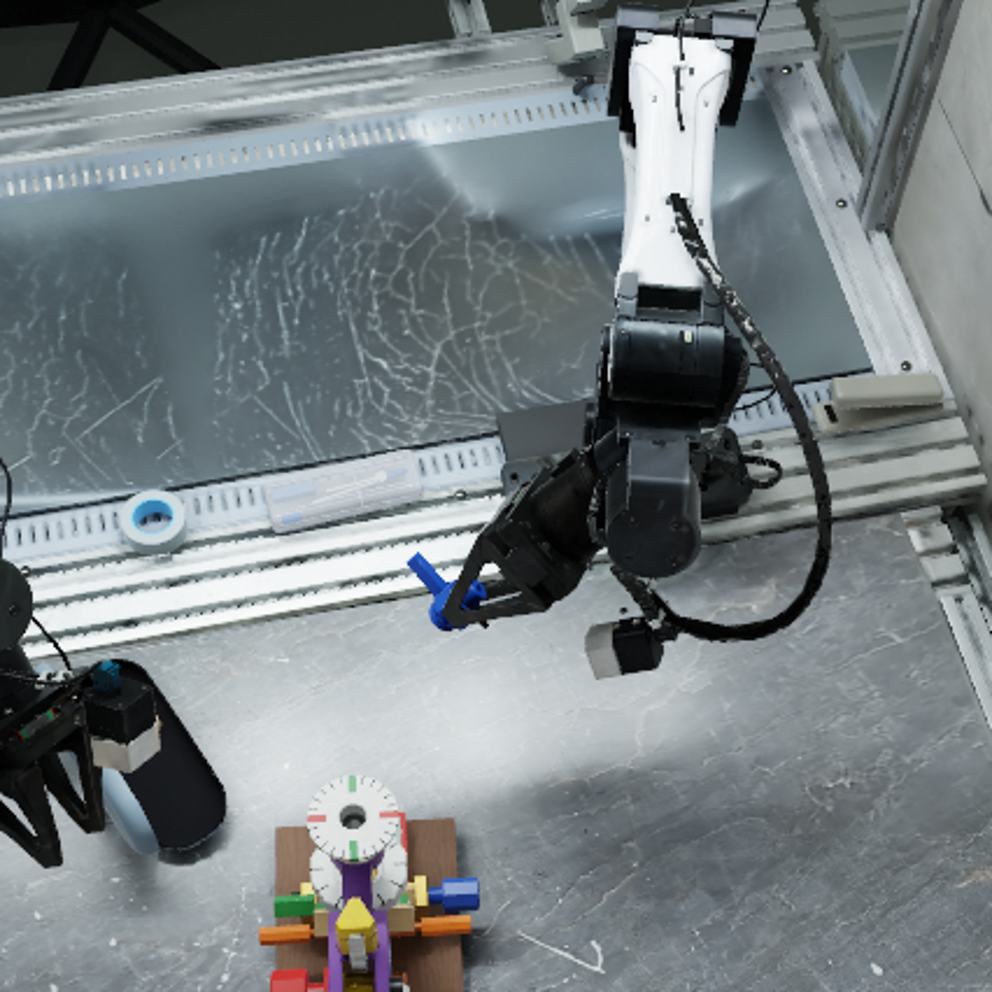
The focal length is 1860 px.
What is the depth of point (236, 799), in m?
1.400
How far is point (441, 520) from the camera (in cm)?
153.0
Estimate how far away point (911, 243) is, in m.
1.674
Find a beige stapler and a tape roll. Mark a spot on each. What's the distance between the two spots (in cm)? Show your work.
Beige stapler: at (860, 394), depth ~ 155.7 cm
Tape roll: at (140, 539), depth ~ 147.6 cm
Offset in the image plane ~ 59.5 cm
Depth offset = 155.7 - 147.6 = 8.1 cm
Distance = sqrt(offset in the image plane**2 + depth offset**2) = sqrt(59.5**2 + 8.1**2) = 60.0 cm
